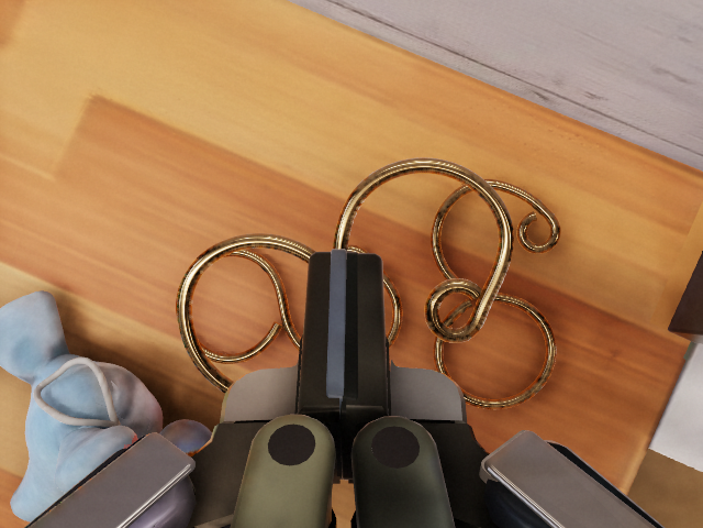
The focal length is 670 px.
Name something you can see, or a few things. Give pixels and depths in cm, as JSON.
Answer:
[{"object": "gold wire hook", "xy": [464, 174], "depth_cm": 13.3}]

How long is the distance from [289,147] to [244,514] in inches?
5.60

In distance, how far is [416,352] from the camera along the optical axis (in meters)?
0.207

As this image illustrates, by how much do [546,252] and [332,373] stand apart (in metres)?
0.123

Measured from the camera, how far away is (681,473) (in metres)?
0.309

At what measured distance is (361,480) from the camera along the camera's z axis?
0.087 metres

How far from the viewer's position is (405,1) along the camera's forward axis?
17.5cm

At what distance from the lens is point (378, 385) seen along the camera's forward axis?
0.101m

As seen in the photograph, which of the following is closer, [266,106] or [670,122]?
[670,122]

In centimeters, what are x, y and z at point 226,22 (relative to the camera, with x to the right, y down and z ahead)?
(-3.9, -7.6, 20.9)

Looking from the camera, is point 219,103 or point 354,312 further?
point 219,103

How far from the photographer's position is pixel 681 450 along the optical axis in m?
0.204

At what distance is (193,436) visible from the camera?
7.30 inches

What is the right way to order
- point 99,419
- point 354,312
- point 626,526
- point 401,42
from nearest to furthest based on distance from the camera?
point 626,526, point 354,312, point 99,419, point 401,42

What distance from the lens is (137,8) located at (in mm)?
210

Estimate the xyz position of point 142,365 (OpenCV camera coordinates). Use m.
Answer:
(-0.066, 0.032, 0.209)

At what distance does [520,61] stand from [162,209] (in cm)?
11.5

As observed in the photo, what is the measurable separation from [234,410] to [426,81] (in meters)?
0.138
